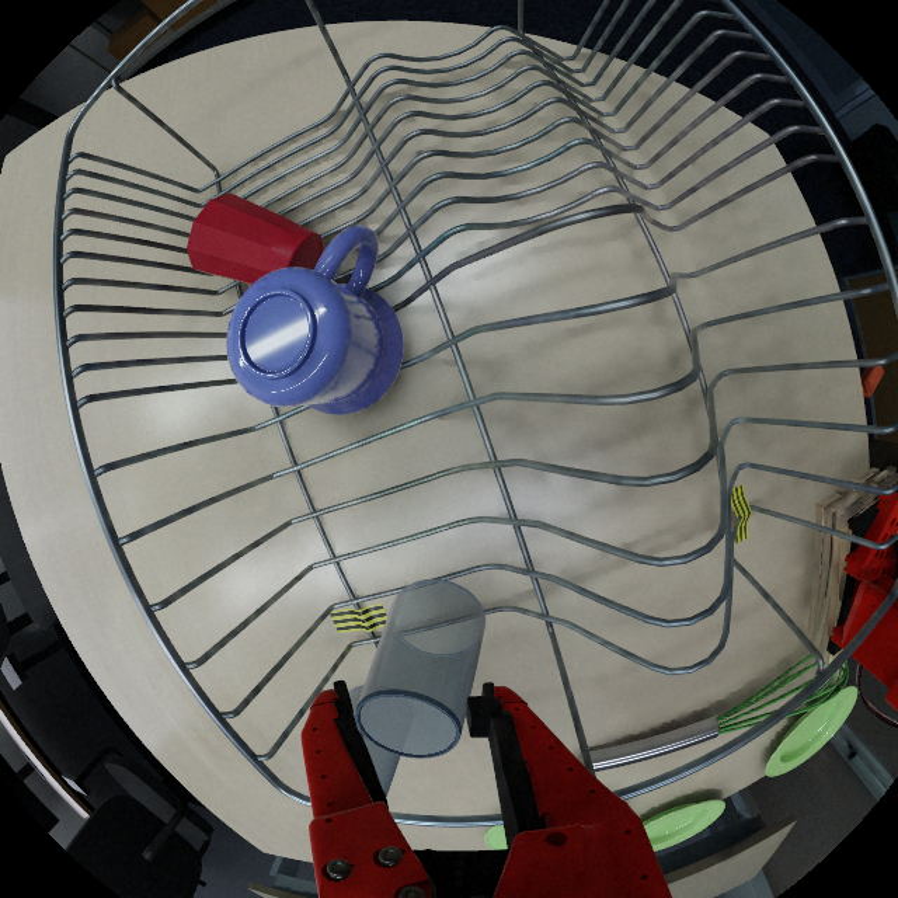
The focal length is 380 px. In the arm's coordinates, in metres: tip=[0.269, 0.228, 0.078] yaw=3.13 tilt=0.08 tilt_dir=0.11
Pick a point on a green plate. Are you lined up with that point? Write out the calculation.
Green plate: pixel (667, 821)
Where the gripper would land: (442, 594)
Offset right in the picture ~ 0.235 m
Offset up in the picture ~ -0.319 m
Picture right, in the arm's axes = (cos(yaw), sin(yaw)) = (cos(3.13), sin(3.13)) = (-1.000, 0.012)
Picture up, in the arm's axes = (-sin(yaw), cos(yaw)) = (-0.012, -1.000)
Move = offset right * picture right + offset up * picture up = 0.235 * (-1.000, 0.012) + (-0.319) * (-0.012, -1.000) = (-0.231, 0.322) m
Target = tip + move = (0.269, 0.228) + (-0.231, 0.322) = (0.038, 0.550) m
Distance to move = sqrt((-0.231)**2 + 0.322**2) = 0.396 m
Lined up (within 0.02 m)? 0.396 >= 0.02, so no
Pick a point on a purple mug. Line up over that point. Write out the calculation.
Purple mug: pixel (299, 361)
Where the gripper would land: (442, 594)
Offset right in the picture ~ -0.037 m
Offset up in the picture ~ 0.113 m
Picture right, in the arm's axes = (cos(yaw), sin(yaw)) = (cos(3.13), sin(3.13)) = (-1.000, 0.012)
Picture up, in the arm's axes = (-sin(yaw), cos(yaw)) = (-0.012, -1.000)
Move = offset right * picture right + offset up * picture up = -0.037 * (-1.000, 0.012) + 0.113 * (-0.012, -1.000) = (0.036, -0.113) m
Target = tip + move = (0.269, 0.228) + (0.036, -0.113) = (0.305, 0.115) m
Distance to move = sqrt(0.036**2 + (-0.113)**2) = 0.119 m
Lined up already (within 0.02 m)? 0.119 >= 0.02, so no
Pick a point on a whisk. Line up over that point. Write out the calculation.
Whisk: pixel (664, 740)
Where the gripper would land: (442, 594)
Offset right in the picture ~ 0.153 m
Offset up in the picture ~ -0.124 m
Picture right, in the arm's axes = (cos(yaw), sin(yaw)) = (cos(3.13), sin(3.13)) = (-1.000, 0.012)
Picture up, in the arm's axes = (-sin(yaw), cos(yaw)) = (-0.012, -1.000)
Move = offset right * picture right + offset up * picture up = 0.153 * (-1.000, 0.012) + (-0.124) * (-0.012, -1.000) = (-0.152, 0.126) m
Target = tip + move = (0.269, 0.228) + (-0.152, 0.126) = (0.117, 0.354) m
Distance to move = sqrt((-0.152)**2 + 0.126**2) = 0.197 m
Lined up already (within 0.02 m)? 0.197 >= 0.02, so no
